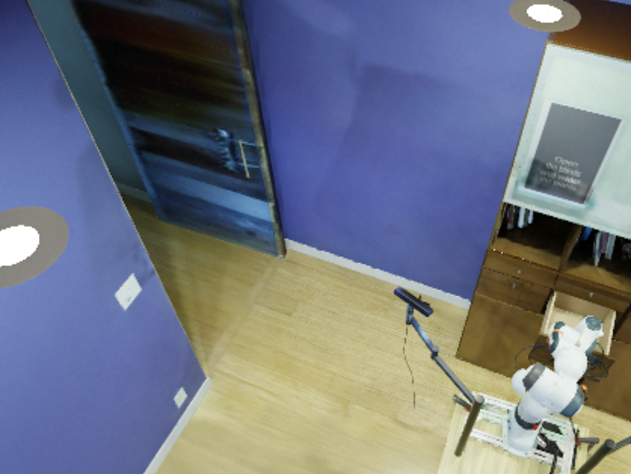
Question: What's the depth of the drawer seen at 509,289 in this frame, in centimetres? No need to be exact. Return JSON.
Answer: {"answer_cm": 278}

Question: More than 550cm between the camera and the spot at 464,266? Return JSON.
Answer: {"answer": false}

Question: Say the depth of the spot at 595,307. [centimetres] No need to be exact. Return JSON.
Answer: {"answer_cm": 268}

Question: Estimate the camera's range to the spot at 535,420. [centimetres] No need to be exact. Return JSON.
Answer: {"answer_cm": 224}

Question: Distance of the spot at 474,71 from the lens, in centimetres? No need to be exact. Return JSON.
Answer: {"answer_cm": 248}

Question: depth from camera for the spot at 495,76
[centimetres] No need to be exact. Return JSON.
Answer: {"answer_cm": 245}

